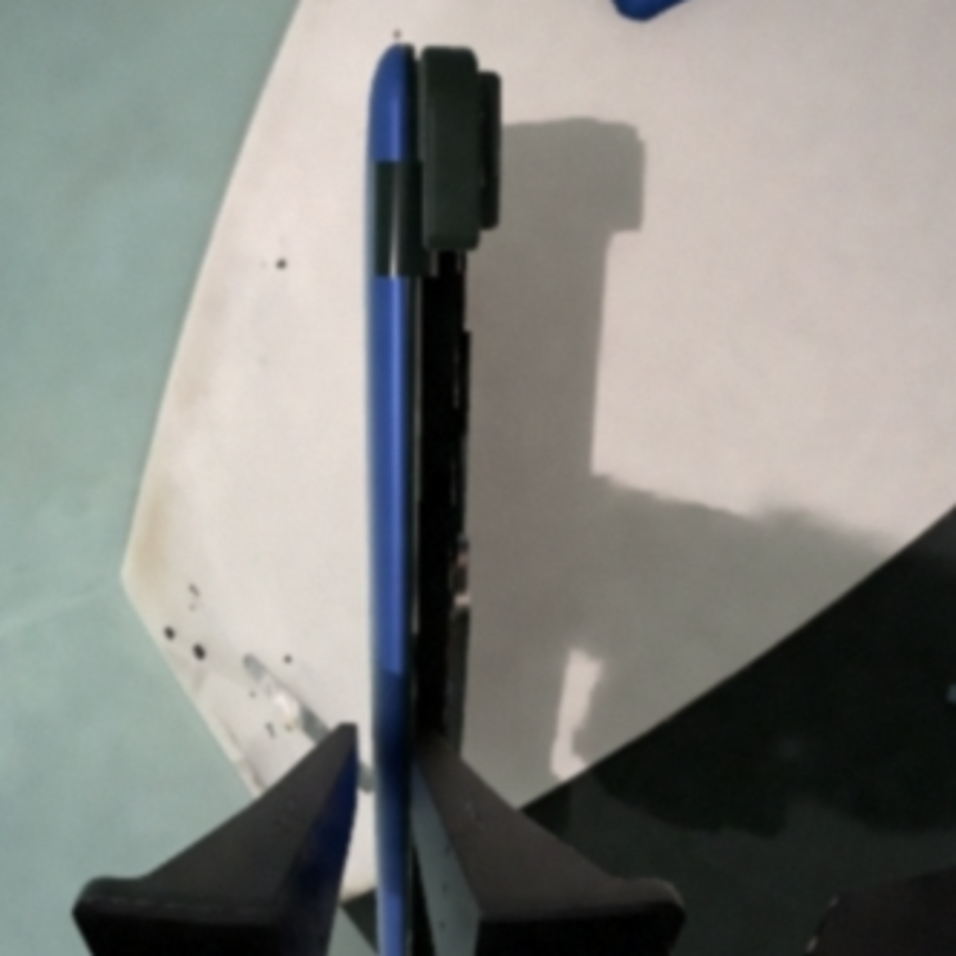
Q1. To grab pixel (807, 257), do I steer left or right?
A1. right

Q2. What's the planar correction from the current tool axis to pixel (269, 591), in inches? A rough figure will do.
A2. left by 3, down by 4

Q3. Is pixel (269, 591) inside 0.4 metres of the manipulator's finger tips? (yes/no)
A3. yes

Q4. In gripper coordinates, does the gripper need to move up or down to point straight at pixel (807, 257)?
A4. up

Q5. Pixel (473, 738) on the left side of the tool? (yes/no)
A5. no

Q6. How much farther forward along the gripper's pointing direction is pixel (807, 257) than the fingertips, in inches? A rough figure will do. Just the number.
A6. 2

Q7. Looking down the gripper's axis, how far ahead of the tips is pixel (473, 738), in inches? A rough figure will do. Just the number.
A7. 5

